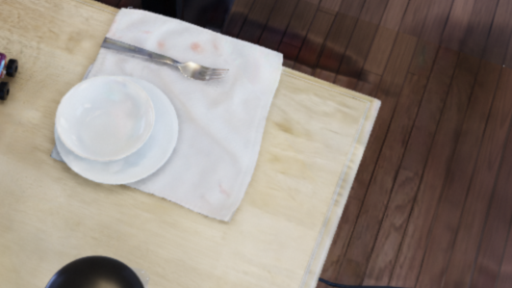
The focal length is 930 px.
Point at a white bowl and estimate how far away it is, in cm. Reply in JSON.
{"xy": [111, 117], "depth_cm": 133.8}
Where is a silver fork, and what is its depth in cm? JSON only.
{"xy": [189, 69], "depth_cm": 139.0}
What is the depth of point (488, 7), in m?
2.605
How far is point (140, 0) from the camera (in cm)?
260.9
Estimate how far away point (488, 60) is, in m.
2.502
